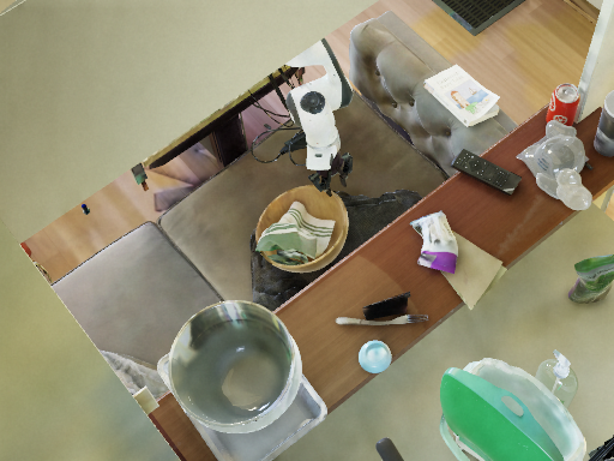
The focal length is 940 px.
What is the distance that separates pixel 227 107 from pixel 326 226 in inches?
18.43

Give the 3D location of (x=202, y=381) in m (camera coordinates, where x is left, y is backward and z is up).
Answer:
(0.221, -1.986, -0.316)

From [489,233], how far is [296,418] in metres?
0.624

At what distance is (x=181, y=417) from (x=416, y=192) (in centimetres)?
119.8

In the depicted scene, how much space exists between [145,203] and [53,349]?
2367 millimetres

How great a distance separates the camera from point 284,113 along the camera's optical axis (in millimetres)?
3741

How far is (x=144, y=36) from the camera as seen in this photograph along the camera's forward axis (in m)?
0.948

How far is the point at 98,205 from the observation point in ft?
11.822

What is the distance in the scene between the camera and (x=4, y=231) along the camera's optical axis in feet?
3.340

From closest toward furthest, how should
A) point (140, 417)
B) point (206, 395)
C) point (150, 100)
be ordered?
1. point (150, 100)
2. point (140, 417)
3. point (206, 395)

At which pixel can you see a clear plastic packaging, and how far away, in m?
(561,163), 2.197 m

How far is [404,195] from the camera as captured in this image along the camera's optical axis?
2908 millimetres

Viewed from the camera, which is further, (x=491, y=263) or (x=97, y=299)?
(x=97, y=299)

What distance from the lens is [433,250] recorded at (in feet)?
7.010

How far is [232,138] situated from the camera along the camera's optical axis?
118.80 inches

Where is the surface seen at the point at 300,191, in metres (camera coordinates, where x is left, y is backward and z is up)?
(0.020, -2.810, 0.116)

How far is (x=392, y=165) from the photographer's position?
3.026 meters

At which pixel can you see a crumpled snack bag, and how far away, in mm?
(439, 258), 2148 mm

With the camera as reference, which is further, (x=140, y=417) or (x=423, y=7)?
(x=423, y=7)

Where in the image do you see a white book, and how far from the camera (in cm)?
(464, 103), 276.2 cm
